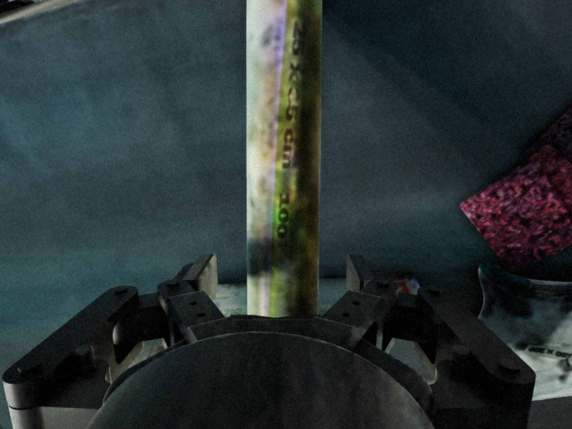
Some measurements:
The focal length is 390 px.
Input: From the camera, how far is the pink mottled strip located at (559, 173) (mm)?
Output: 262 mm
Input: Does the spot at pixel (159, 71) fall at a range of less than 100 mm from the camera? (Y/N)
Output: N
Input: Roughly how far is the spot at pixel (361, 344) from the pink mottled strip located at (559, 173) in the actual scene (mm)?
Output: 233 mm
Input: Let me know the depth of the spot at pixel (530, 416). Report lengths in mm.
Output: 414 mm
Input: How far into the scene is the spot at pixel (358, 6), counting from the camera (mm)?
Output: 221 mm
Input: the spot at pixel (361, 344) vs the spot at pixel (474, 145), which is further away
Output: The spot at pixel (474, 145)
Input: depth from camera for the spot at pixel (520, 56)
Report lengths in mm.
Output: 231 mm
Input: What distance separates the spot at pixel (2, 356) from the camera (mm)?
Output: 380 mm
